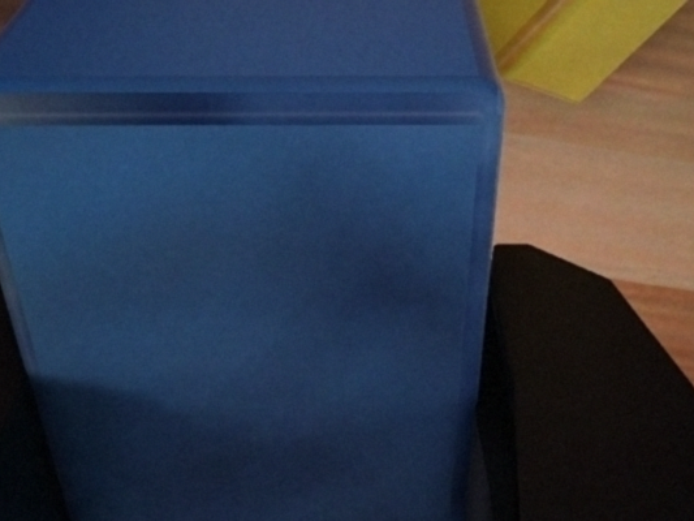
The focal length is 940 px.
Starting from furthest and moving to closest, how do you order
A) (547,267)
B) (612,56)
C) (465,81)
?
(612,56), (547,267), (465,81)

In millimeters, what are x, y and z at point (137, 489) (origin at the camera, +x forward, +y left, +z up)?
(64, 14, -16)

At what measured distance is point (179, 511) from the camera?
0.07 m

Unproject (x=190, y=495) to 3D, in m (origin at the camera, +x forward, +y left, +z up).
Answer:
(0.065, 0.011, -0.016)

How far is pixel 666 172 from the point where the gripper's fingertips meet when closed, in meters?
0.12

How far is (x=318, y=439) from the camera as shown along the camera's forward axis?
61 millimetres

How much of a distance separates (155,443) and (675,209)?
0.14m

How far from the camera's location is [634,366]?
6.1 centimetres

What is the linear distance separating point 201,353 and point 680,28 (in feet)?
0.43

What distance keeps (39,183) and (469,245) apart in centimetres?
2.3

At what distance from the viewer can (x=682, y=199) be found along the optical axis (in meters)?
0.18

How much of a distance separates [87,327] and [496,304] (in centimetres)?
2.9

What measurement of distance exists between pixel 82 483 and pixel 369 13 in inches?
1.44

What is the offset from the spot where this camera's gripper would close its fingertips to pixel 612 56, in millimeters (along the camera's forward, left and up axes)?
(47, -42, 35)

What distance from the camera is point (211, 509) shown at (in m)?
0.07

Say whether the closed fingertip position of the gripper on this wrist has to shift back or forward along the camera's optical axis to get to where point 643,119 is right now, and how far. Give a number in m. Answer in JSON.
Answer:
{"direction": "forward", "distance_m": 0.091}

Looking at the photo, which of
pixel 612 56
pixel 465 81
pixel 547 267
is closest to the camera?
pixel 465 81

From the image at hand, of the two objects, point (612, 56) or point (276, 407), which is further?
point (612, 56)

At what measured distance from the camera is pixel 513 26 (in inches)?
4.38

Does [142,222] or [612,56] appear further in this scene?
[612,56]

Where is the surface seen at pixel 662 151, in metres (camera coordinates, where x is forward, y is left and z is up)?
(0.175, -0.059, 0.020)

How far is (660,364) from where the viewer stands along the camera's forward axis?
0.06 metres

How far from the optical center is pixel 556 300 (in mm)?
68

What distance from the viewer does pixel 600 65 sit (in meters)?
0.13
